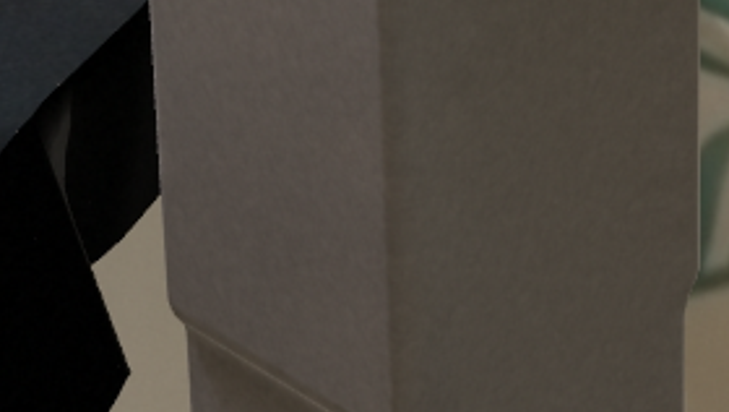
1. Along the viewing direction, how far away is the point at 311,157 (meters)?
Maybe 2.75 m.
2. Which one is more in the foreground, the point at 134,61 or the point at 300,61?
The point at 300,61, I think.
3. From the camera, how far is the point at 378,129 (meters)?
That's 2.70 m.
4. Estimate depth: the point at 193,149. Answer in meters.
It's roughly 2.81 m from the lens.
5. i need the depth for the point at 123,376
Answer in meters.
Roughly 3.35 m.
6. Roughly how far is the point at 300,61 from the point at 311,157 in the actual scene (meters)?
approx 0.05 m
7. What is the distance between the camera and the point at 688,204 (meters)?
That's 2.86 m.
